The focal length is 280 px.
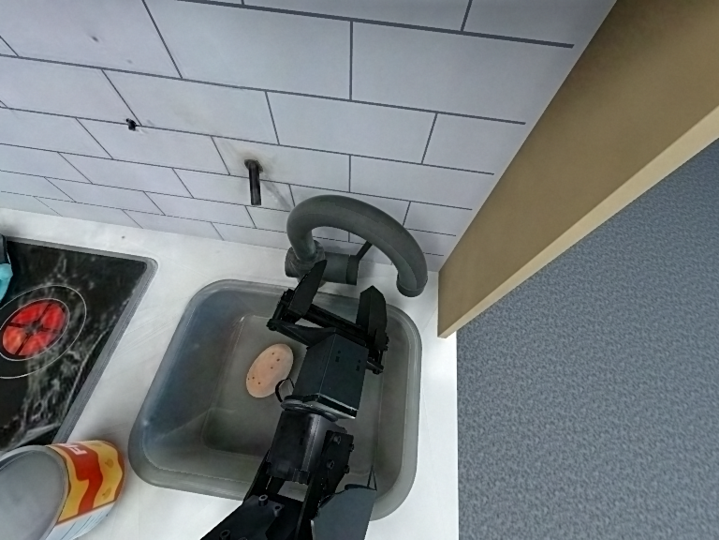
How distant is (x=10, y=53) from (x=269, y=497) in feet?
0.98

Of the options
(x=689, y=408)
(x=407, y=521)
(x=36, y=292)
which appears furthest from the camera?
(x=689, y=408)

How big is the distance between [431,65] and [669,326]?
1.39 m

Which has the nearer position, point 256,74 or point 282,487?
point 256,74

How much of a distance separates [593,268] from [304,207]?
4.256 ft

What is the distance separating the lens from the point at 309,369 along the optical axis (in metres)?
0.19

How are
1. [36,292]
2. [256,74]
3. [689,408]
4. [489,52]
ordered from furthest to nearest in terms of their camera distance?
[689,408] → [36,292] → [256,74] → [489,52]

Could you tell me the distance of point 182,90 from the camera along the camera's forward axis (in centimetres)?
16.9

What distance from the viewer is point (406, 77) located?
145 millimetres

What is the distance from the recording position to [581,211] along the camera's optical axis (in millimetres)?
111

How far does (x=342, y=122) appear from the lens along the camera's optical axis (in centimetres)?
17.2

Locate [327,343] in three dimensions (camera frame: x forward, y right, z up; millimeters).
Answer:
(183, -21, -48)

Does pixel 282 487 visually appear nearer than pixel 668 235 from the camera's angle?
Yes

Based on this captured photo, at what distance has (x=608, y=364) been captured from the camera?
91.8 centimetres

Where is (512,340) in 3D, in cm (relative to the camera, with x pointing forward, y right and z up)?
(94.0, 51.4, -23.7)

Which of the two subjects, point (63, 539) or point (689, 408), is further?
point (689, 408)

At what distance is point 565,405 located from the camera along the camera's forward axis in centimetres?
85.6

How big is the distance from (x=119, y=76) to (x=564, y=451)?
3.797 feet

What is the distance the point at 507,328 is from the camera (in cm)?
95.8

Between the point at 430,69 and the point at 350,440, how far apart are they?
22.5 cm

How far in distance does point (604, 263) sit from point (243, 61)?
1388 mm

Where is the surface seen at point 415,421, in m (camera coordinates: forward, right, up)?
(0.248, 0.049, -0.134)

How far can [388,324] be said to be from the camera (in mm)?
314
